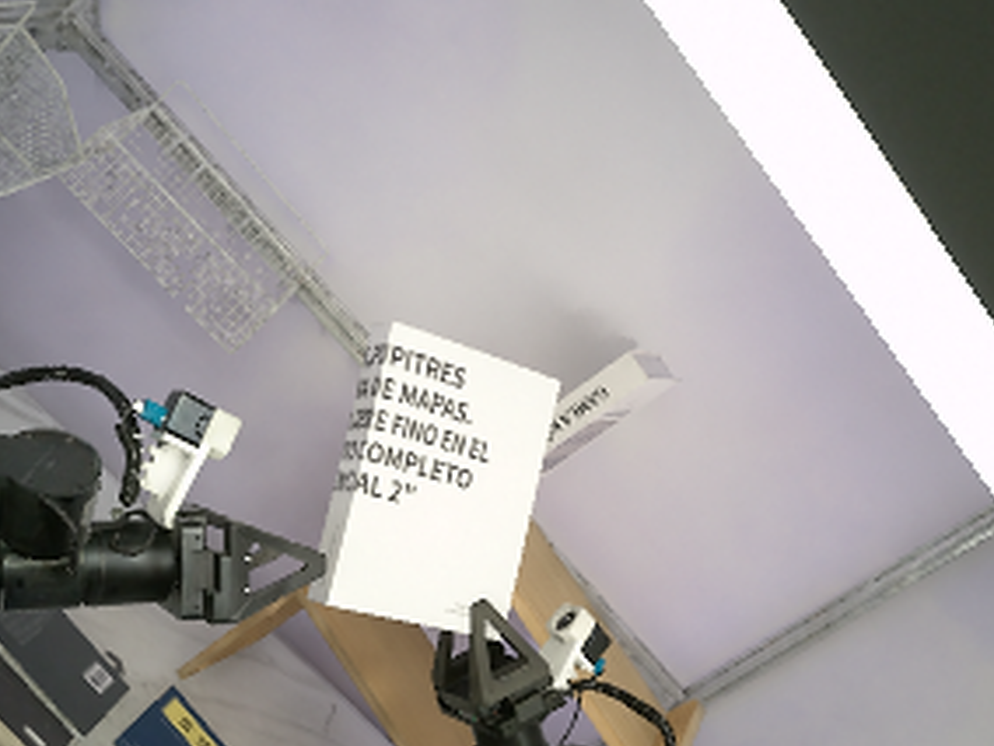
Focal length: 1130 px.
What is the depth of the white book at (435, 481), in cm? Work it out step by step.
True size ≈ 21.5 cm
Endpoints: (404, 619), (467, 347)
Apparent size = √((467 − 404)² + (619 − 347)²) = 279 px
Distance from the camera = focal length × true size / apparent size = 1130 × 21.5 / 279 = 87.1 cm
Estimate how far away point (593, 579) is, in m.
1.550
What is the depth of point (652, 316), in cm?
137.4
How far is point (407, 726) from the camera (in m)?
1.302
